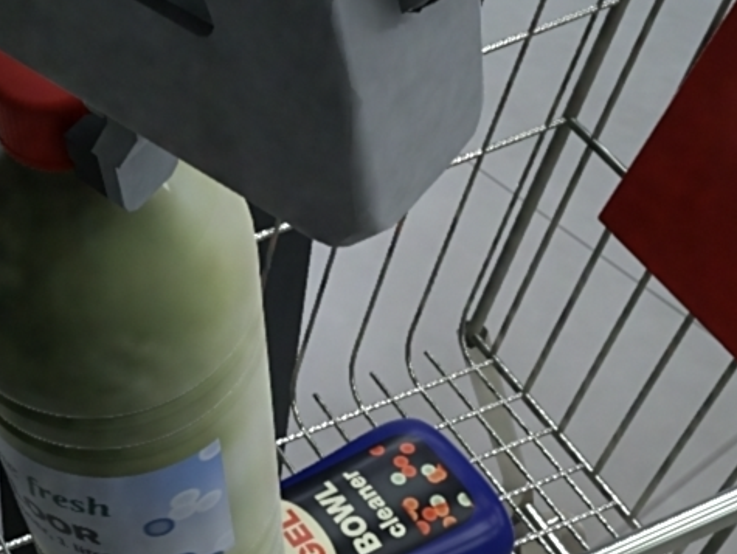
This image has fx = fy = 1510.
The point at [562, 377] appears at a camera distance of 142 cm.
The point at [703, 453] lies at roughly 137 cm from the camera.
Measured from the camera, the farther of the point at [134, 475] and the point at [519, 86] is the point at [519, 86].
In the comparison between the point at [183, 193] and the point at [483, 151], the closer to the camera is the point at [183, 193].
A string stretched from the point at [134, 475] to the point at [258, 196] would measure 15 cm.
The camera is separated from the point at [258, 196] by 25 cm.
